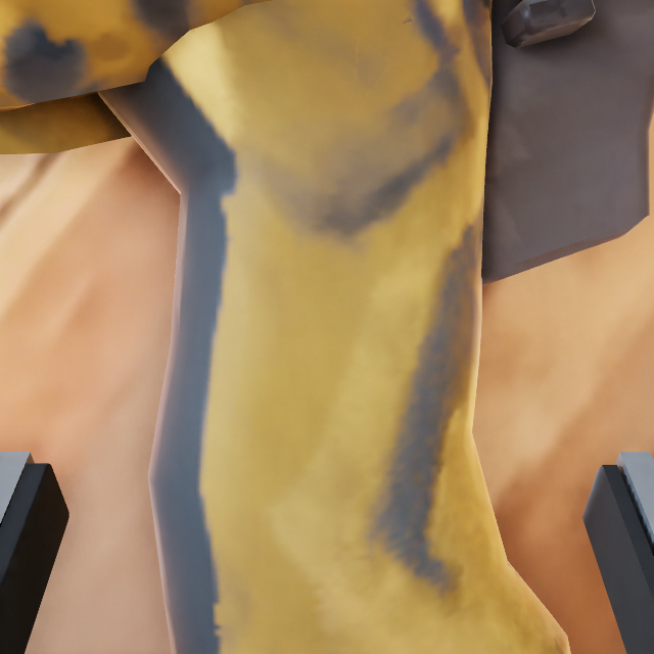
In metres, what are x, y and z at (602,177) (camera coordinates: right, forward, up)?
(0.039, 0.101, 0.021)

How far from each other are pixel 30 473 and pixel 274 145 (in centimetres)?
5.4

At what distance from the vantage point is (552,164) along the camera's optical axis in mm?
100

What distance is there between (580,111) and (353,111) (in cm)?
3.5

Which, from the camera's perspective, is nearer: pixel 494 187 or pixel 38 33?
pixel 38 33

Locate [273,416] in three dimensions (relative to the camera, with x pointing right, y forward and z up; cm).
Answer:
(-0.6, 8.3, -1.0)

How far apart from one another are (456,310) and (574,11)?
0.04 metres

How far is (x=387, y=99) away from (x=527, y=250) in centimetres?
3.0

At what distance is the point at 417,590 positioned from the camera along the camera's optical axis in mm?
86

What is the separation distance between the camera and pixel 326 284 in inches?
3.34

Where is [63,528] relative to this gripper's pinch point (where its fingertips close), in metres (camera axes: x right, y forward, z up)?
(-0.038, 0.001, -0.006)

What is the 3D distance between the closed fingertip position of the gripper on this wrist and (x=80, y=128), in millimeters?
63

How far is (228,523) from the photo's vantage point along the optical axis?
84 mm

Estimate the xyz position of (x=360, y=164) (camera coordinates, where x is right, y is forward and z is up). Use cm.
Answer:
(0.4, 8.6, 2.0)

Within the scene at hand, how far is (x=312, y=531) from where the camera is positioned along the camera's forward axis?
0.274 feet

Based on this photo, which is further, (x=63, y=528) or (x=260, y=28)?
(x=63, y=528)

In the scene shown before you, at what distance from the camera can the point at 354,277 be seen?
8.5 cm

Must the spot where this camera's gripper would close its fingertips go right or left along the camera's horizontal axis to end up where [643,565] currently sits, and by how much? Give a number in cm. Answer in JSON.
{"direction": "right", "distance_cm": 3.8}

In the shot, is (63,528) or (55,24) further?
(63,528)

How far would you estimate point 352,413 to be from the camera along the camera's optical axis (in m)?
0.08

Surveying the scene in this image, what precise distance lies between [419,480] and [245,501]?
0.02 metres

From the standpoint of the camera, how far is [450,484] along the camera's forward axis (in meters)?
0.09

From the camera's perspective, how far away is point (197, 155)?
88 millimetres
